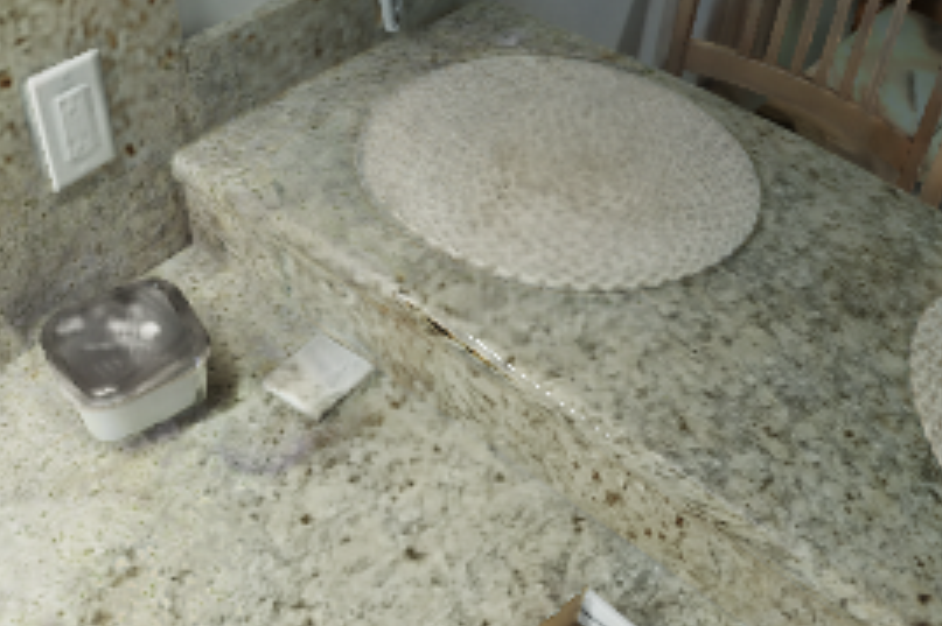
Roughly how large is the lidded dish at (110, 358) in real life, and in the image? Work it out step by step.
Actual size ≈ 13.3 cm
Opposite edges: (59, 387), (202, 326)
Apparent size = sqrt((202 - 59)^2 + (387 - 326)^2) = 155 px
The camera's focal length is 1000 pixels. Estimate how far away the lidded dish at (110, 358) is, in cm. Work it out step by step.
Distance from the camera = focal length * actual size / apparent size = 1000 * 13.3 / 155 = 85.8 cm
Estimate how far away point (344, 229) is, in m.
0.855
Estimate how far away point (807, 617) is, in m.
0.671
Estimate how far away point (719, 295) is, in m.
0.798
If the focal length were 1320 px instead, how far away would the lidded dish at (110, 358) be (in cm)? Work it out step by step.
Distance from the camera = focal length * actual size / apparent size = 1320 * 13.3 / 155 = 113.3 cm
